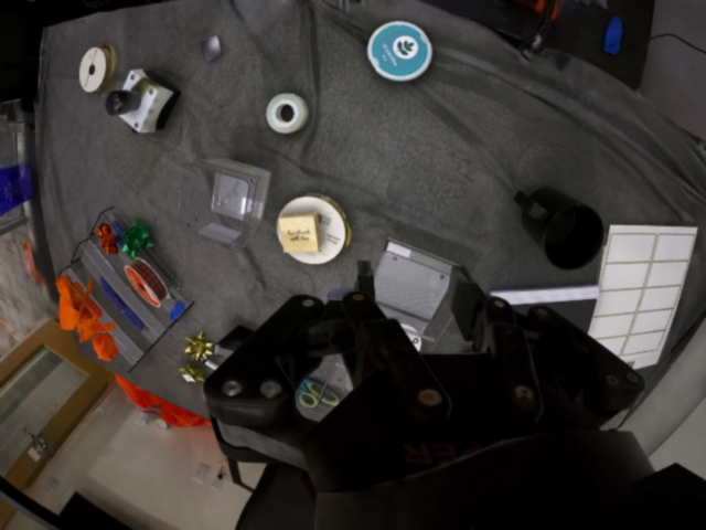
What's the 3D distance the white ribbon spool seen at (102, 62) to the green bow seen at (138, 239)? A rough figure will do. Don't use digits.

thirteen inches

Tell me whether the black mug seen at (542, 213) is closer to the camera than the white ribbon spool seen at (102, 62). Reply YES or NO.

YES

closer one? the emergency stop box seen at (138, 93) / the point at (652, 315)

the emergency stop box seen at (138, 93)

